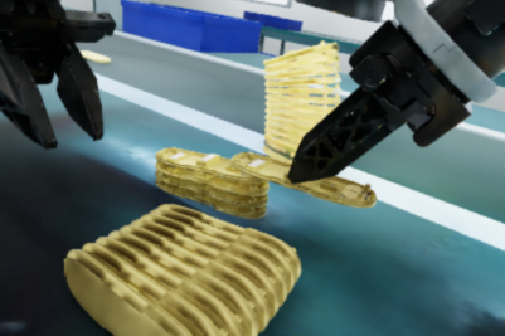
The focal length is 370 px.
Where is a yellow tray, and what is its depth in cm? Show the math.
Position in the image: (265, 165)
Opposite edges: (230, 160), (376, 200)
Apparent size = sqrt((376 - 230)^2 + (200 - 160)^2) = 151 px
Real size: about 9.7 cm
Depth = focal length * real size / apparent size = 370 * 9.7 / 151 = 23.8 cm
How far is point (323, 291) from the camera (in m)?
0.222
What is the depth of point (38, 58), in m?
0.235
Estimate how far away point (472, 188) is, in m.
0.438
